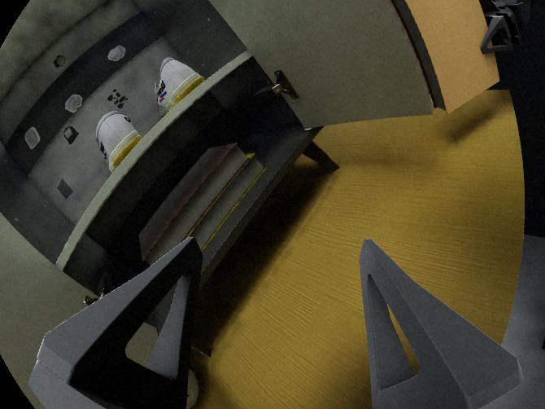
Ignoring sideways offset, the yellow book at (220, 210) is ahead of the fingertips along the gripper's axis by 235 mm.
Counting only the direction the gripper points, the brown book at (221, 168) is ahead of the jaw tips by 272 mm.
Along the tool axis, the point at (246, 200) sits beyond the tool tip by 250 mm.
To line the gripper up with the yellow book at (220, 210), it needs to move 129 mm to the left.
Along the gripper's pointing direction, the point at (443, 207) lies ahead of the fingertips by 174 mm.
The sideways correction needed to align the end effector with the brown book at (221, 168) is 125 mm to the left.
